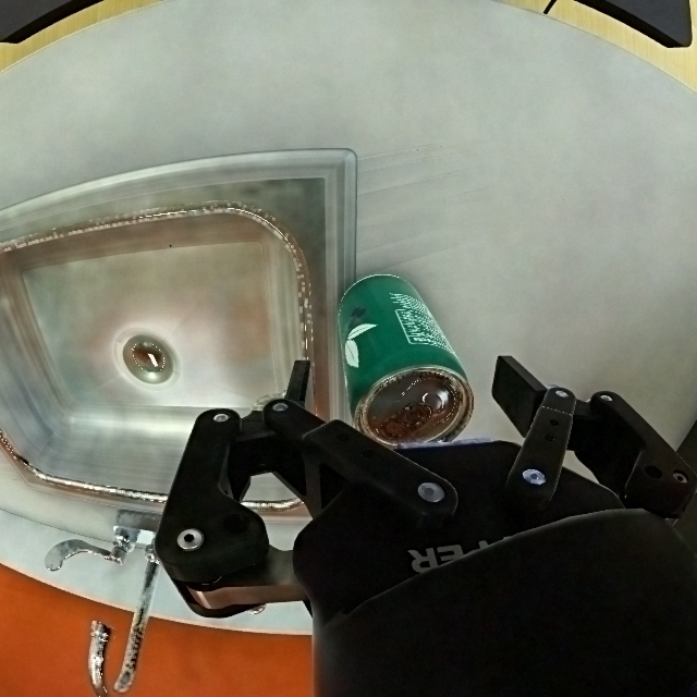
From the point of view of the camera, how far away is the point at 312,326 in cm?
24.2

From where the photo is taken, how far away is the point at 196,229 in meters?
0.30

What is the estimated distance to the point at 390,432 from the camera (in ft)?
0.52

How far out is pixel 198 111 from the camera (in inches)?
6.49

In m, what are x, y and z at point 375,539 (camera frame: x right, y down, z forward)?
(0.005, 0.039, 0.066)

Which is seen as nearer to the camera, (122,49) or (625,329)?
(122,49)

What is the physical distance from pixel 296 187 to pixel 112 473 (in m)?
0.41

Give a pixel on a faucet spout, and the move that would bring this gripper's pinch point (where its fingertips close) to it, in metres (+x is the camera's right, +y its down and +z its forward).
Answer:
(100, 650), offset (-0.237, 0.250, 0.005)

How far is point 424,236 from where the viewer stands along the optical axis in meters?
0.21

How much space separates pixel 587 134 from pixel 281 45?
0.20 meters

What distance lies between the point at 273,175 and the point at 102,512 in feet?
1.57

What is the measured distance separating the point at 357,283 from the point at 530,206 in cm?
12.8

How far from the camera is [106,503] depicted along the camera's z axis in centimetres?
36.0

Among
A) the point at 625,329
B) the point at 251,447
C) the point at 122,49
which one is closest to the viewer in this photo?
the point at 251,447

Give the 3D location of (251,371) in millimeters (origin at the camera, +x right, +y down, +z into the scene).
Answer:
(-111, 27, 397)

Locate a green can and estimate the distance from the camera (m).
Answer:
(413,368), 0.138 m

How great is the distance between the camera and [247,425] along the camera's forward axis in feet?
0.36

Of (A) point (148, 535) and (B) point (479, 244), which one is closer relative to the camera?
(B) point (479, 244)

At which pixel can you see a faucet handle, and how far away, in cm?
(71, 547), 31.3 cm

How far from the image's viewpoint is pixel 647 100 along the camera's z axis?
153 millimetres
